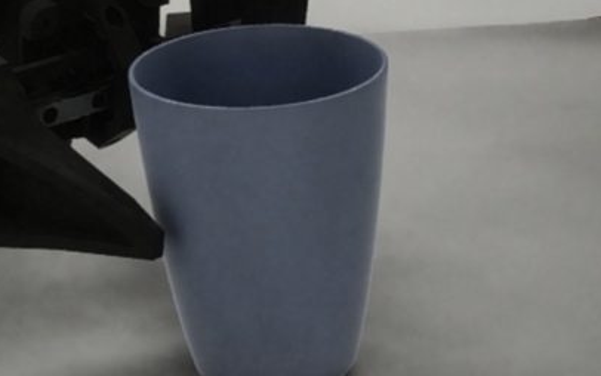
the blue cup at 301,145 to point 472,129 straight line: 10.4 inches
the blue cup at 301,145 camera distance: 12.3 inches
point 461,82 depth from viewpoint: 24.6 inches
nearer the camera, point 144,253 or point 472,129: point 144,253
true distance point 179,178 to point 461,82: 12.9 inches
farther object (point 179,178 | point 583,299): point 583,299
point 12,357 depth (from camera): 15.5 inches
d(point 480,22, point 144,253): 21.5 inches
